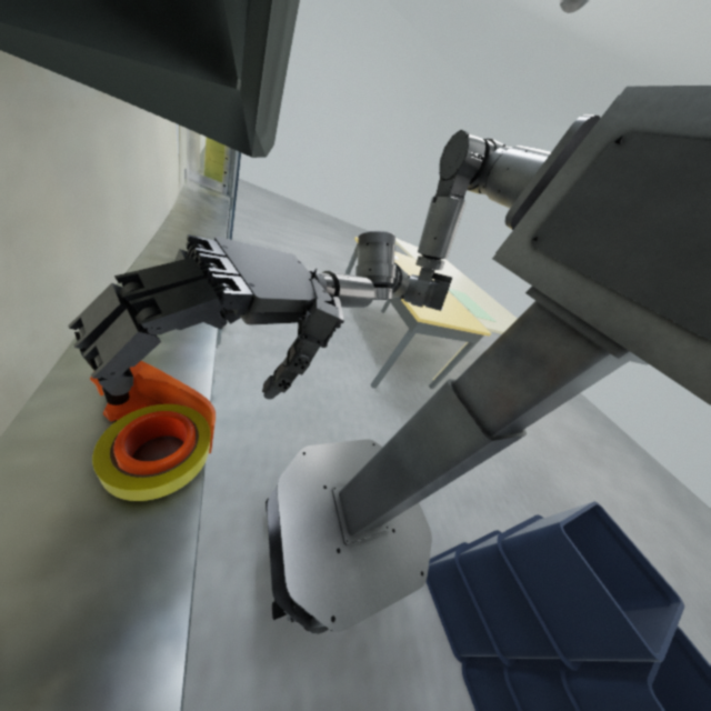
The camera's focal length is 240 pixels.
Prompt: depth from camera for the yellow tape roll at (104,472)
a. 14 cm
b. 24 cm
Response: b.

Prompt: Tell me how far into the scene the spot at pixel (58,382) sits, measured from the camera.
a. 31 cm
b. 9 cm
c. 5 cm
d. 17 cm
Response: a.

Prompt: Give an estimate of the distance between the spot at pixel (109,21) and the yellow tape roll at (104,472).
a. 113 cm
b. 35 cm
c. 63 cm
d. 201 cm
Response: b.

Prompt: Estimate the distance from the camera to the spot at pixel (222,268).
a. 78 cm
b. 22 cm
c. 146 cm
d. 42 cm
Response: b.

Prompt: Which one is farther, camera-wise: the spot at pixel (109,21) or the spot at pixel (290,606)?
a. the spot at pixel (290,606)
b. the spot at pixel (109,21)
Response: a.

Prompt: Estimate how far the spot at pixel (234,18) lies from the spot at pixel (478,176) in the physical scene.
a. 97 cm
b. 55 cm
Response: b.

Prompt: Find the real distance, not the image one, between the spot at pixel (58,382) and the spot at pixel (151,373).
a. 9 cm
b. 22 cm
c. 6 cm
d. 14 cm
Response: d.

